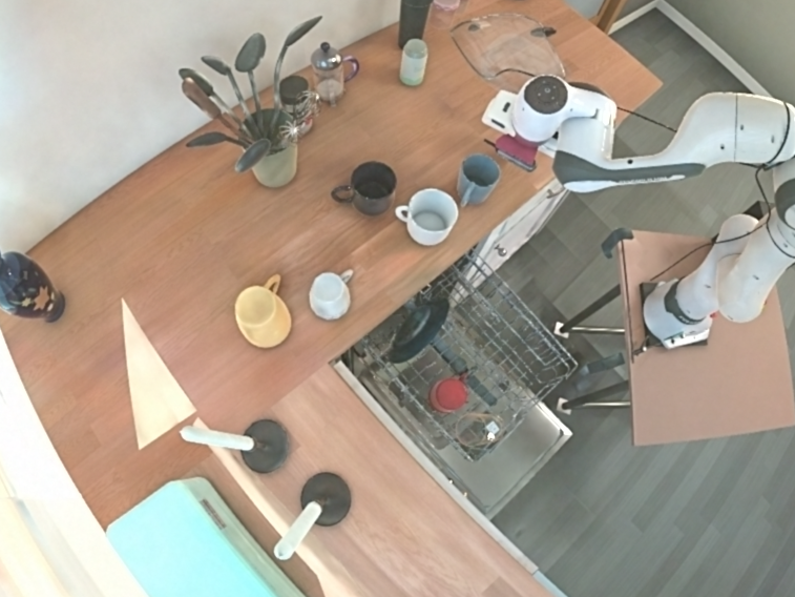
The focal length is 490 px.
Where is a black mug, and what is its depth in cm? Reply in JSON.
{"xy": [376, 190], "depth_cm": 110.1}
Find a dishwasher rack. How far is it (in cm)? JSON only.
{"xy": [438, 347], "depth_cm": 126.8}
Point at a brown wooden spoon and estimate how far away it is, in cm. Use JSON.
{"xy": [211, 107], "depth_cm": 85.8}
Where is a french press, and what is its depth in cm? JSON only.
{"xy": [327, 90], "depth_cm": 114.9}
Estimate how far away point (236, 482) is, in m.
0.80
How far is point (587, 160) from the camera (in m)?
0.76
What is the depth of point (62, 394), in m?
0.79
